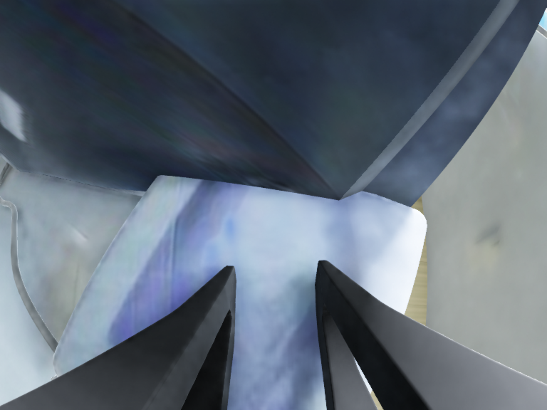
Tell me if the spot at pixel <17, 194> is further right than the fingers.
No.
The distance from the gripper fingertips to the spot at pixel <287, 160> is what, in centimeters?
About 4.0 cm.
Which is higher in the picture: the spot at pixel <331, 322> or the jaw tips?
The jaw tips.
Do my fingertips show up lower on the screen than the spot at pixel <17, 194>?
Yes.
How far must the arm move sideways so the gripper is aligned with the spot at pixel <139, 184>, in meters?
Left 0.069 m.
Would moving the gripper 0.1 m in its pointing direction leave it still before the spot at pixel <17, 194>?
No.
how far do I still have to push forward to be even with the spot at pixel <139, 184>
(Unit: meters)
About 0.044 m.
